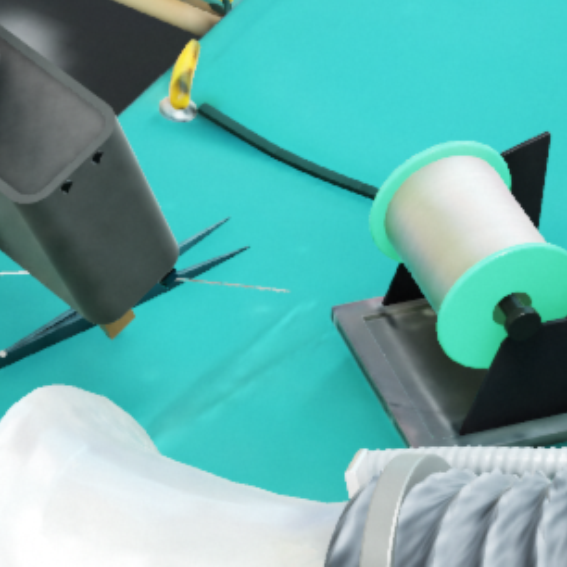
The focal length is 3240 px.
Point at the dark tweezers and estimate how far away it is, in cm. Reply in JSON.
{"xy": [41, 341], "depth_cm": 128.2}
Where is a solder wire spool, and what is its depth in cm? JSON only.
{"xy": [456, 189], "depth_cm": 123.1}
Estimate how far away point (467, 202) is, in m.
1.224
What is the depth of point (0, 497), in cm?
100.4
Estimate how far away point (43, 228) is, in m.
1.137
